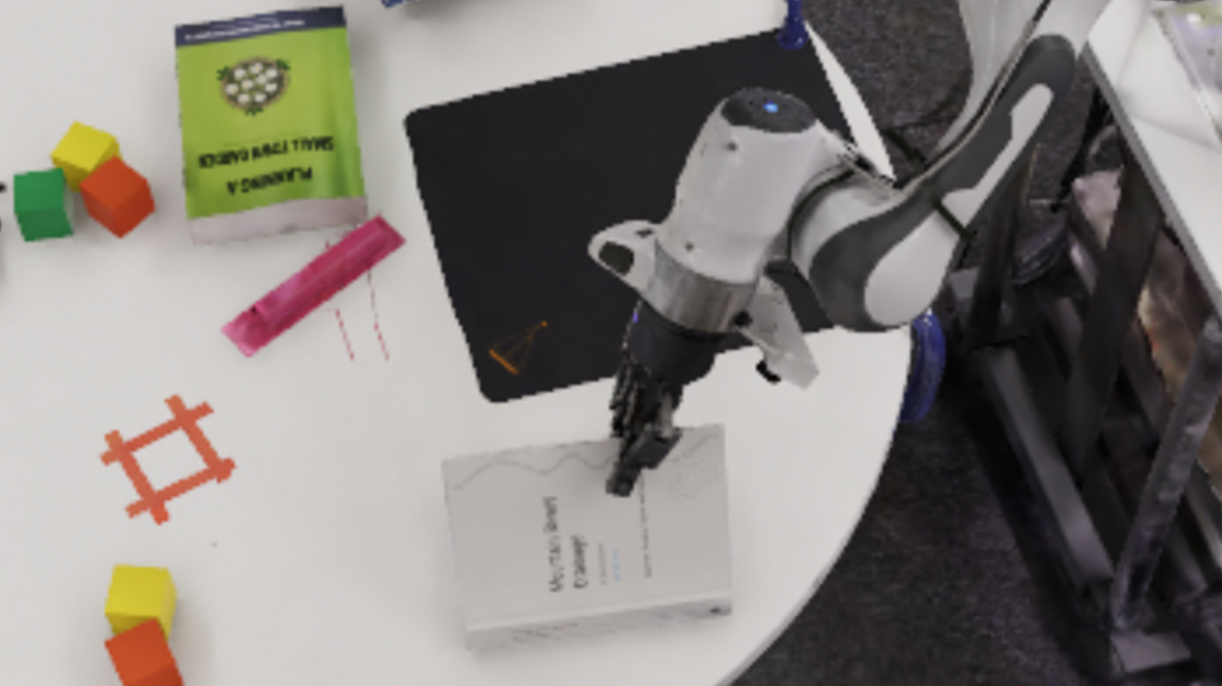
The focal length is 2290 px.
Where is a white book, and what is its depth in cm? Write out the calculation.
Location: (516, 586)
Opposite edges: (455, 553), (728, 517)
Apparent span = √((728 - 455)² + (553 - 517)²) = 275 px
Actual span ≈ 23.4 cm
Distance = focal length × actual span / apparent span = 2290 × 23.4 / 275 = 194.9 cm
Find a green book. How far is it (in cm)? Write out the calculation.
Location: (271, 89)
Opposite edges: (182, 134), (356, 115)
Apparent span = √((356 - 182)² + (134 - 115)²) = 175 px
Actual span ≈ 17.6 cm
Distance = focal length × actual span / apparent span = 2290 × 17.6 / 175 = 230.3 cm
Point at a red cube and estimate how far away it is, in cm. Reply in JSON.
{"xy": [120, 211], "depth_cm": 226.6}
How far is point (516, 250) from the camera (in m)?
2.252
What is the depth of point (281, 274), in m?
2.259
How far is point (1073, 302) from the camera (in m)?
2.924
